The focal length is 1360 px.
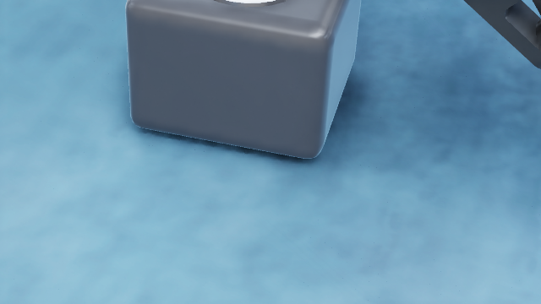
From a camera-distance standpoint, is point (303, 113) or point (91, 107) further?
point (91, 107)

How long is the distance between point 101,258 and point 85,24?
0.108 metres

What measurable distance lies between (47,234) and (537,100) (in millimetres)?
175

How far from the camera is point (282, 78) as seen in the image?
420 mm

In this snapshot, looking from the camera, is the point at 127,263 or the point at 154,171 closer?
the point at 127,263

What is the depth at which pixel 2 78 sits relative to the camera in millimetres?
468

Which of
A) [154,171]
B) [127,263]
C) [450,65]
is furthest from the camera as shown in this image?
[450,65]

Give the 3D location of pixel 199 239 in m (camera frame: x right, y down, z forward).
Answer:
(-0.022, 0.027, 0.423)

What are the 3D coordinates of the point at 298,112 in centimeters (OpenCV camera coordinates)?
(0.9, -1.2, 42.8)

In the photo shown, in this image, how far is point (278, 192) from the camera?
43.8cm

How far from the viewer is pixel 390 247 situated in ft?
1.393

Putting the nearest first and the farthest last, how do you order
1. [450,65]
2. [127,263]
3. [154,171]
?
[127,263]
[154,171]
[450,65]

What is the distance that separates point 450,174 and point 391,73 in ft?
0.166

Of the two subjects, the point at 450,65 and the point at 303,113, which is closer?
the point at 303,113

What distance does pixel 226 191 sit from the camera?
0.437m

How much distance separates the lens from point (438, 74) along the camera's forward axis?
480 millimetres

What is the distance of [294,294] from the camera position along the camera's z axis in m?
0.410

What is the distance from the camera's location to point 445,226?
1.416 feet

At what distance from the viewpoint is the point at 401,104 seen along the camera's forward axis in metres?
0.469

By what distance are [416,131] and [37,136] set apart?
127 millimetres

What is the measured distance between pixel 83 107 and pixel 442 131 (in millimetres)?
122

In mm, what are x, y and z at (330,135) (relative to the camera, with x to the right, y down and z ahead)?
(20, -6, 457)

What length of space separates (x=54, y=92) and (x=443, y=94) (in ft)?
0.440
